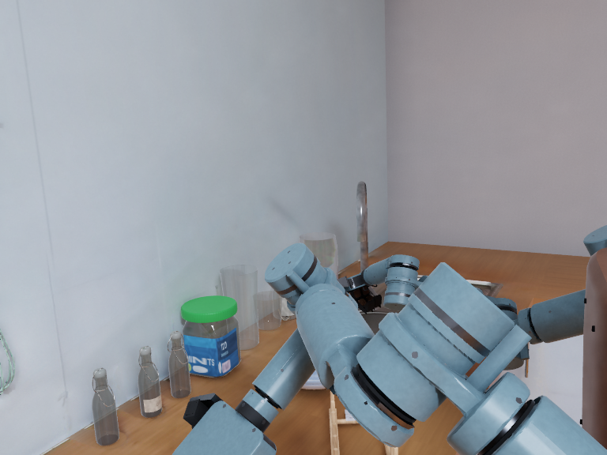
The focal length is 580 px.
Relative to the camera, the light wooden dish rack near (333, 412) sits at a depth of 111 centimetres.
The estimated depth of the point at (510, 278) from the camera is 208 centimetres.
Between the point at (444, 411) and the point at (421, 325), the object deeper in the scene is the point at (444, 411).
Between the point at (584, 453) and the swing top bottle near (107, 426), the one closer to the camera is the point at (584, 453).
Straight-line distance, the light wooden dish rack near (333, 412) to the swing top bottle near (107, 426): 45 centimetres.
Relative to the camera, the point at (606, 232) sits at a depth of 105 centimetres.
